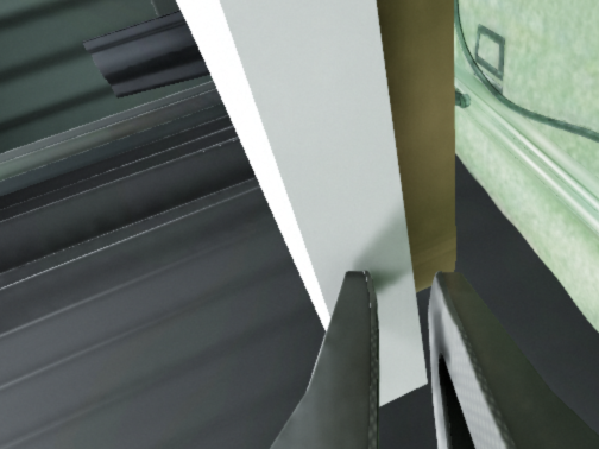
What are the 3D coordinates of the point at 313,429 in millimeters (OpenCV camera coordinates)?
(2, 23, 57)

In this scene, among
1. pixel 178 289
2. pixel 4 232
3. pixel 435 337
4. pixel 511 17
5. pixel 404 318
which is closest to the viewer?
pixel 435 337

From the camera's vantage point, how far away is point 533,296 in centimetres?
112.9

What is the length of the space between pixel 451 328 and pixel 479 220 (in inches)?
50.82

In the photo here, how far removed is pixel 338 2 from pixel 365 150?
0.92 inches

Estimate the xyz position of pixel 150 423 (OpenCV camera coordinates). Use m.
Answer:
(-0.319, 0.432, 1.139)

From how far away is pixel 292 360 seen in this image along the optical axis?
115.9 cm

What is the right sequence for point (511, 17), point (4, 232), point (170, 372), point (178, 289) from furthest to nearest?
point (4, 232), point (178, 289), point (170, 372), point (511, 17)

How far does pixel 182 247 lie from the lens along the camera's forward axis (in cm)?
141.4

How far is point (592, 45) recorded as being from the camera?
0.763m

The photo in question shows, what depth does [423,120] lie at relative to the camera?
0.102m

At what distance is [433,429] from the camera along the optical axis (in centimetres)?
100.8

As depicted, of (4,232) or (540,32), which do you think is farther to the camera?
(4,232)

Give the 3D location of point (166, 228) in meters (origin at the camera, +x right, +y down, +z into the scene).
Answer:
(-0.359, 0.011, 1.433)

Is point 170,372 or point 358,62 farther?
point 170,372

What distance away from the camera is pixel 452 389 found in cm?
8.5

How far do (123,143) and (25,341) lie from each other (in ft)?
1.758

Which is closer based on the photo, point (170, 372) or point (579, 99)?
point (579, 99)

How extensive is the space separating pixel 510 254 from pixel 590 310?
0.221m

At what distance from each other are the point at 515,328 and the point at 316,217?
3.777 feet

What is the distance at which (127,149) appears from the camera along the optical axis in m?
1.334

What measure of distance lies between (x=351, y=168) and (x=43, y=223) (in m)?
1.719

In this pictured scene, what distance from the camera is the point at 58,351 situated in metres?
1.303
